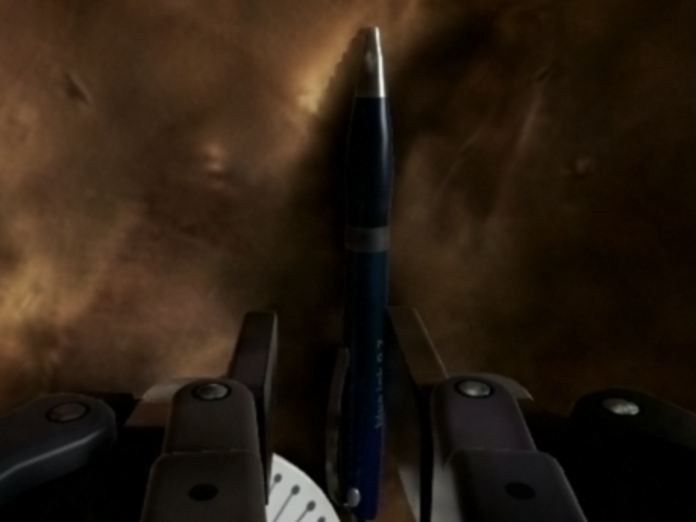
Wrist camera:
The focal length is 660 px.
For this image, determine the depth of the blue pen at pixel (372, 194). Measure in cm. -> Around 15.4 centimeters
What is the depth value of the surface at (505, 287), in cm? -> Around 17.5 centimeters
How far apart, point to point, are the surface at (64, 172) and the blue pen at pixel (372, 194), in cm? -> Around 6.8 centimeters
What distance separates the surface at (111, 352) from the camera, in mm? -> Around 156 millimeters
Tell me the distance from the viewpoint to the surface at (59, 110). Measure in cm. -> Around 12.4 centimeters
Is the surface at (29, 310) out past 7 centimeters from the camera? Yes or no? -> Yes
